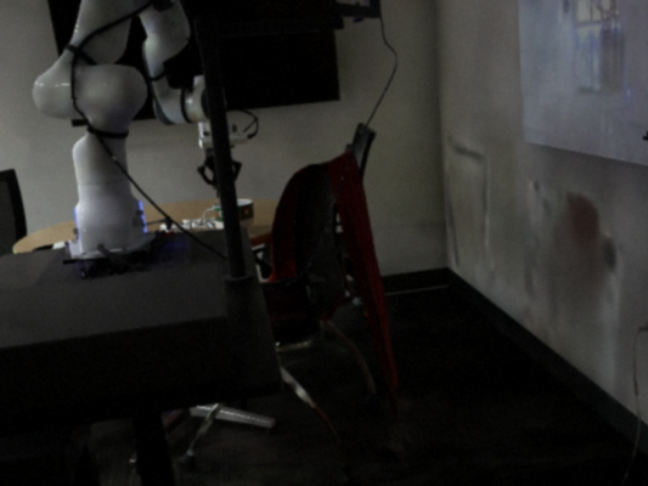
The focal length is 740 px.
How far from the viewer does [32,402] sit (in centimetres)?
94.2

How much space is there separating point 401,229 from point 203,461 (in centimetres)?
182.0

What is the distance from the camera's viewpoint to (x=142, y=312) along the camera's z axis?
1008 millimetres

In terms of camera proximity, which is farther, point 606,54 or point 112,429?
point 112,429

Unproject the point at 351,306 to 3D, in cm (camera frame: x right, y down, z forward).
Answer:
(14.3, 32.5, 377.1)

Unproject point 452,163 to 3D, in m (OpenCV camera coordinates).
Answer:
(0.634, -0.392, 3.631)

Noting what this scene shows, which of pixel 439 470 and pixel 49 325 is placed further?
pixel 439 470

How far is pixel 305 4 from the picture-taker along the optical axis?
3.36 m

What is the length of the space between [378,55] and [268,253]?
1.21 m

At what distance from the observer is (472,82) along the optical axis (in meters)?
3.22

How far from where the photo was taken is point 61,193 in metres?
3.55

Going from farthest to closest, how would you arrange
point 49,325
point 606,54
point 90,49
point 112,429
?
point 112,429, point 606,54, point 90,49, point 49,325

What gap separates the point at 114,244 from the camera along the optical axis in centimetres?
157.1

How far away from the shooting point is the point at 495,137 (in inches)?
119.19

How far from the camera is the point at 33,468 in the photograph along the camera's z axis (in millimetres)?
863

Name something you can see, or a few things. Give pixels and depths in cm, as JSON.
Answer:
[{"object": "red cloth", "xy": [349, 199], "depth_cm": 214.1}]

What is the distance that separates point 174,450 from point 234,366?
159.5 centimetres

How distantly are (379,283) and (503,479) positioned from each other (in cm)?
68.2
